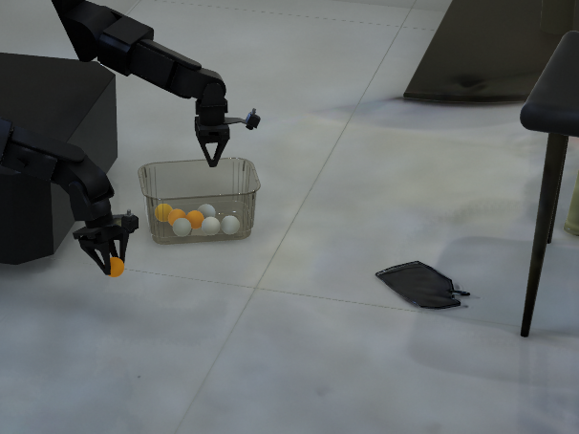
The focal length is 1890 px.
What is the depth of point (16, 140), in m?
3.672
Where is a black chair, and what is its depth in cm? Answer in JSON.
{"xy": [554, 119], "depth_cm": 350.8}
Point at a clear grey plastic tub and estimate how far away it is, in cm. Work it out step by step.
Location: (186, 191)
Opposite edges: (144, 204), (255, 197)
Apparent size = sqrt((255 - 144)**2 + (204 - 197)**2) = 111 px
Real size ~ 23.9 cm
Distance from the camera = focal length * real size / apparent size = 1890 * 23.9 / 111 = 406.9 cm
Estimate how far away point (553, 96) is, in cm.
355.9
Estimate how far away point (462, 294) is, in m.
3.865
